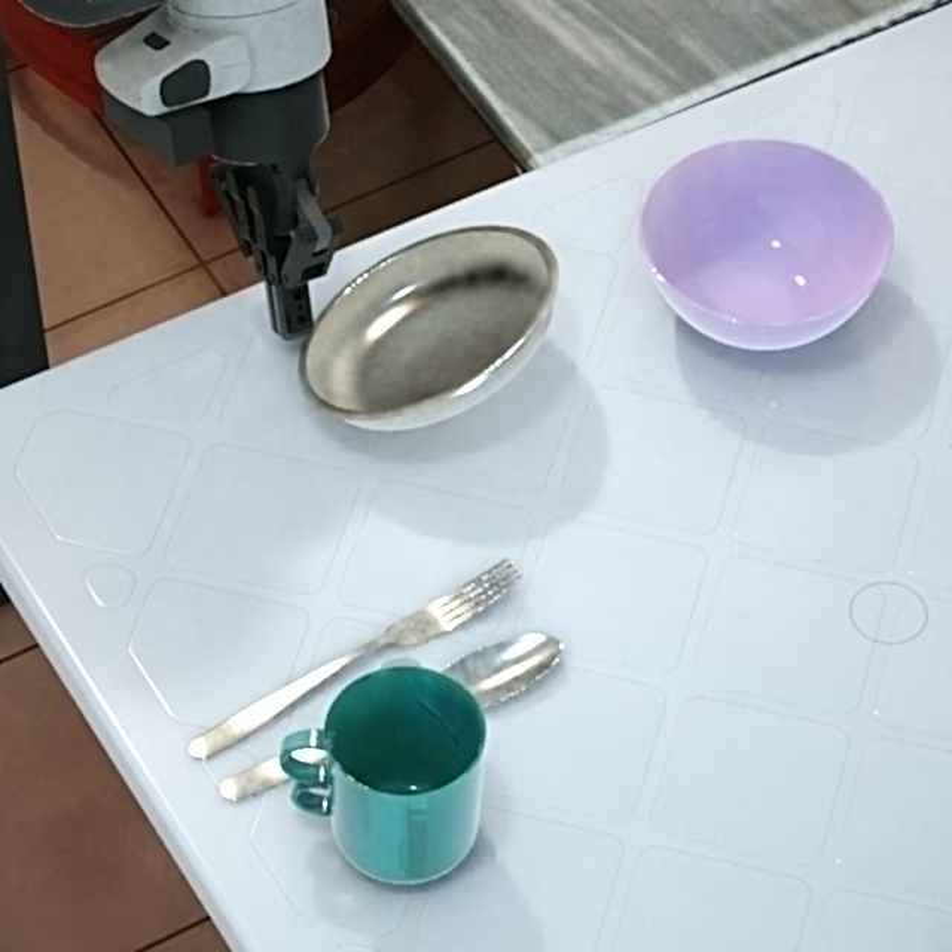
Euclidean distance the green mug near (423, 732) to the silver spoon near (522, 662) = 0.10m.
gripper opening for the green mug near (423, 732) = 0.11m.
